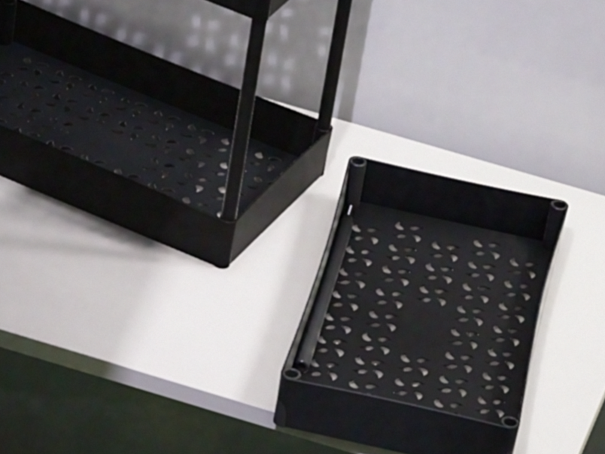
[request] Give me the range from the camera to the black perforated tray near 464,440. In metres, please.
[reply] 3.00 metres
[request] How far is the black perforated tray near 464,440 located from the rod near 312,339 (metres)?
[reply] 0.17 metres
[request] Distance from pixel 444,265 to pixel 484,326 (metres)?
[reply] 0.09 metres
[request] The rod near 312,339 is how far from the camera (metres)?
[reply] 3.10 metres
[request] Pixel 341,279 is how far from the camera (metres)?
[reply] 3.20 metres
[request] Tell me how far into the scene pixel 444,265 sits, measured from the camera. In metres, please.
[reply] 3.24 metres
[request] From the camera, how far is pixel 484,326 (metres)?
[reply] 3.17 metres
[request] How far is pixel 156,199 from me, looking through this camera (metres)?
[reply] 3.19 metres
